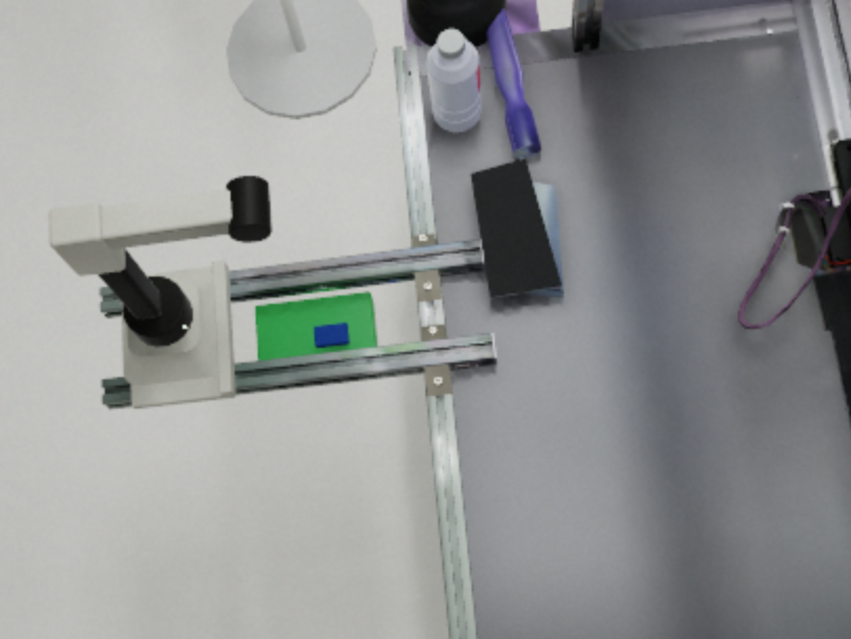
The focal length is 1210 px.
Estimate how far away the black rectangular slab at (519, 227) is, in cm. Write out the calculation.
Actual size: about 7.4 cm
Edges: (480, 234), (544, 223)
Size in pixels = sqrt((544 - 480)^2 + (234 - 223)^2) = 65 px
Distance from the camera = focal length * actual size / size in pixels = 1210 * 7.4 / 65 = 137.8 cm
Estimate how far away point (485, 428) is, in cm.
134.4
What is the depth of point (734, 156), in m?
1.388
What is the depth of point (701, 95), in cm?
141.5
